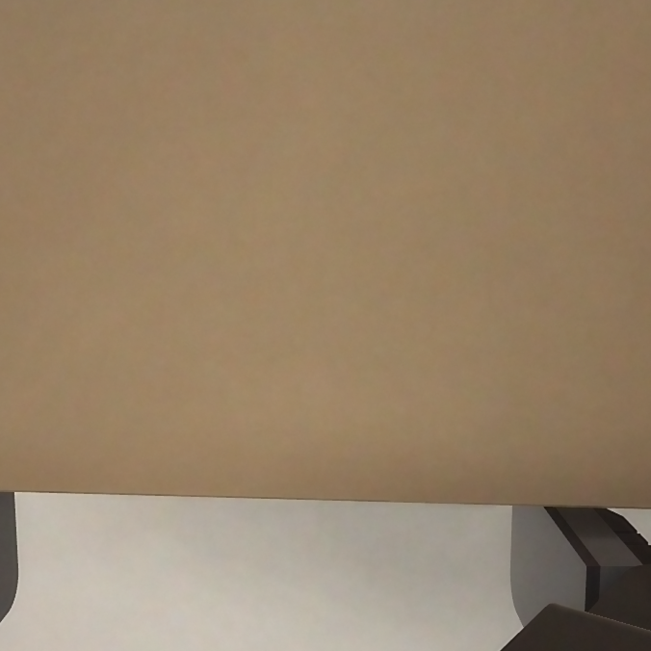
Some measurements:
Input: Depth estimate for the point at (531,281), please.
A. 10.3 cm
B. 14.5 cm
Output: A
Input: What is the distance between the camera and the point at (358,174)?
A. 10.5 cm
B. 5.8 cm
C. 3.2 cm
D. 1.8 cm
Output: A
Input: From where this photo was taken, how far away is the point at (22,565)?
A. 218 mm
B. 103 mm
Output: A
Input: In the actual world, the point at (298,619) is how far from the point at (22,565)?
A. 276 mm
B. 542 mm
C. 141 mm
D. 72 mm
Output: D
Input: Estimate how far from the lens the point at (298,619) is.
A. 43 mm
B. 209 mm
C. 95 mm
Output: B
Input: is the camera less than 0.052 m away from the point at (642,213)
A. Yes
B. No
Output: B
